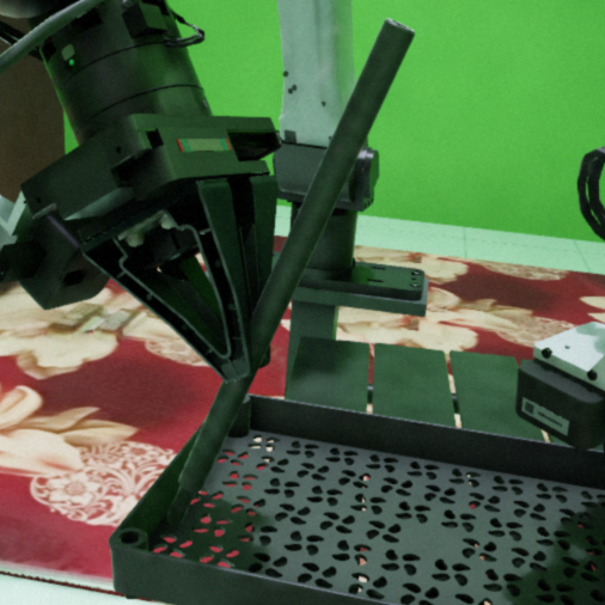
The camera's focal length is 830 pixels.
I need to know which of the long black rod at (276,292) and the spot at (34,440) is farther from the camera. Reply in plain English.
It's the spot at (34,440).
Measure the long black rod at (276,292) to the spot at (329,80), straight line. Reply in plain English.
Estimated: 36.8 centimeters.
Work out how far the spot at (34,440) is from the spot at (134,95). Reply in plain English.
Best guess: 122.2 centimeters.
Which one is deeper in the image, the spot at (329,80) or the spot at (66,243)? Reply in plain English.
Looks like the spot at (329,80).
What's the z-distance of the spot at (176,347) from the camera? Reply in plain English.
Approximately 186.4 centimeters.
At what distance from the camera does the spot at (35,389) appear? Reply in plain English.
161.7 centimeters or so.
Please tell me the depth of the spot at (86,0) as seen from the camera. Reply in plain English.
28.7 centimeters.
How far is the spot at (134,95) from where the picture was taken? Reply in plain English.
That's 32.5 centimeters.
